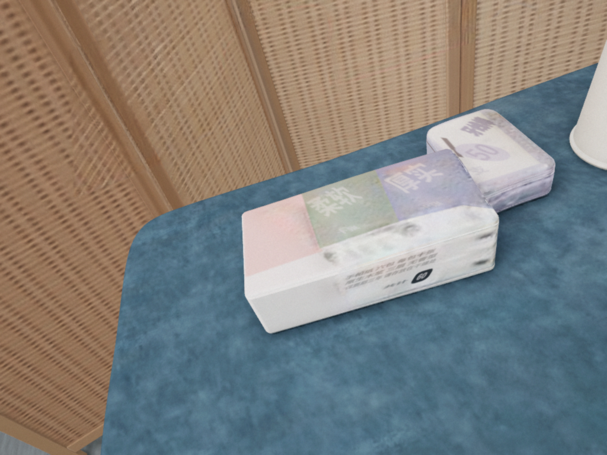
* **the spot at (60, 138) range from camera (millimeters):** 644
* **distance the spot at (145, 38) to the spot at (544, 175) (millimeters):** 675
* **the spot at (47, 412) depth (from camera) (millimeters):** 919
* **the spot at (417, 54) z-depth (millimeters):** 1059
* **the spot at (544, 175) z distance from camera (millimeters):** 297
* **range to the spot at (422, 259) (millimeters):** 261
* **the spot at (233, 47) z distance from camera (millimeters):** 1003
